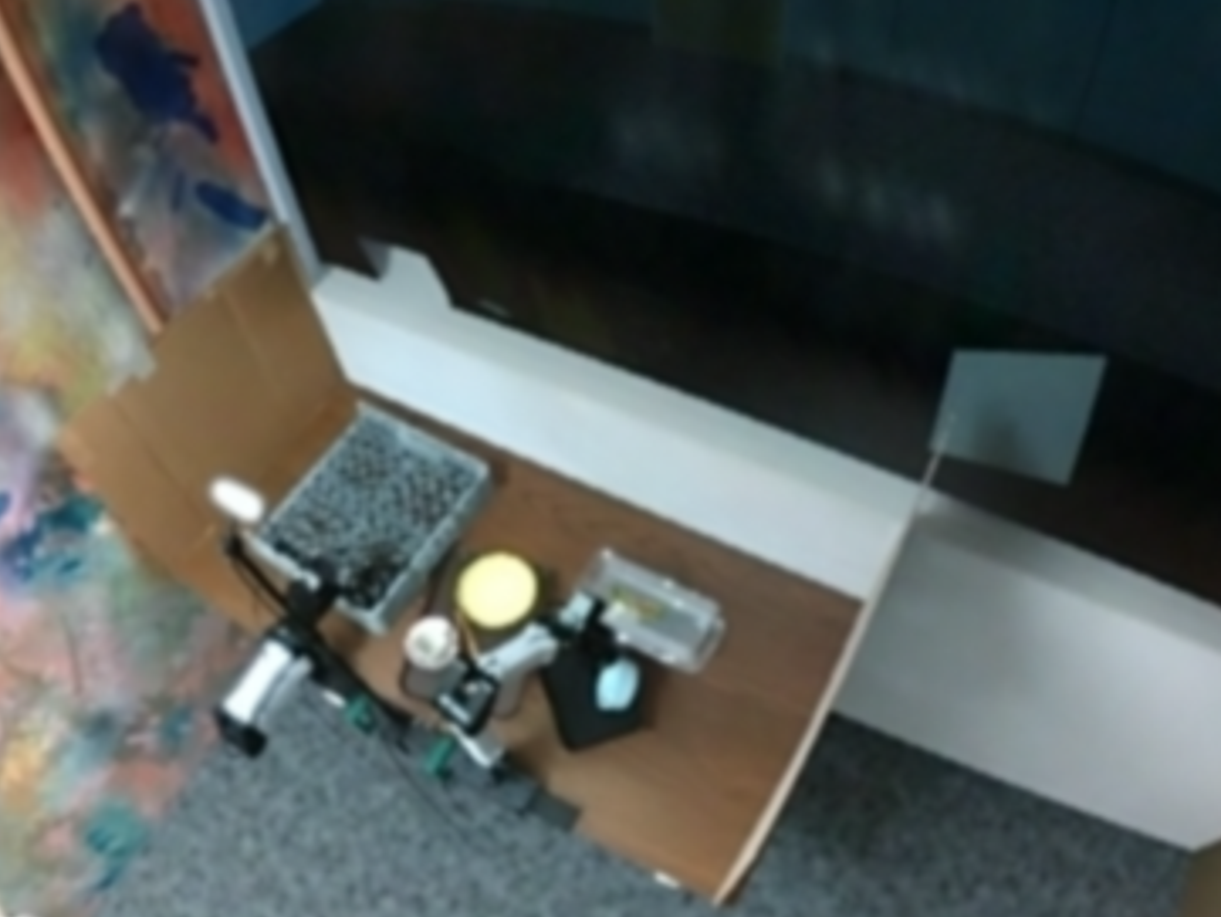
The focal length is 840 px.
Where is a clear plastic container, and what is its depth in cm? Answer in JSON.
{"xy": [671, 631], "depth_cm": 191.9}
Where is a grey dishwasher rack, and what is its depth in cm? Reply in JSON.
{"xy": [434, 465], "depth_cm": 221.9}
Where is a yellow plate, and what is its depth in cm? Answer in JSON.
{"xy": [481, 587], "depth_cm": 200.4}
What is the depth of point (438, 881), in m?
2.254
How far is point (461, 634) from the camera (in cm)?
192.7
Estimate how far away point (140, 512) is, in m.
1.873
